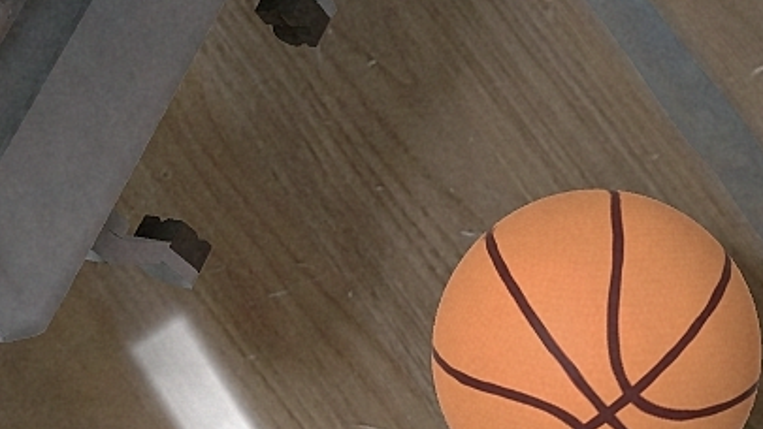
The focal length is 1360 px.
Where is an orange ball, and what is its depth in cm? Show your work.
Location: (637, 377)
Edge pixels: (431, 353), (761, 353)
Apparent span = 761 - 431 = 330 px
Physical span ≈ 11.1 cm
Depth = focal length * physical span / apparent span = 1360 * 11.1 / 330 = 45.7 cm
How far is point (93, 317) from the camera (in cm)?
56.7
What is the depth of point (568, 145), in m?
0.55
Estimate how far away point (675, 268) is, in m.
0.44
